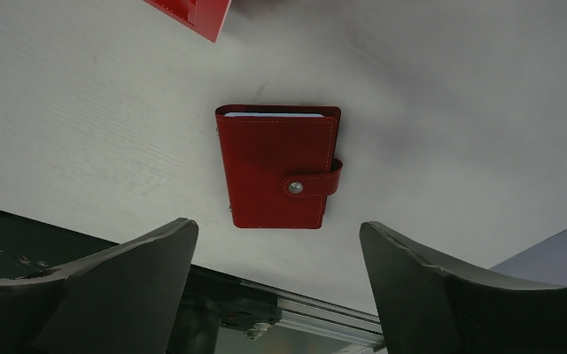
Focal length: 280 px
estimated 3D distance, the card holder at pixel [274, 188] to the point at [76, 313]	14.7 centimeters
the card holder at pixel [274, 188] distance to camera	20.6 centimeters
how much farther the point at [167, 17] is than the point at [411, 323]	5.0 centimeters
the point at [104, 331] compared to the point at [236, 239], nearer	The point at [104, 331]
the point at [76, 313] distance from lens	6.8 centimeters
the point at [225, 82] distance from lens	17.0 centimeters
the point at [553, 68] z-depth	16.2 centimeters
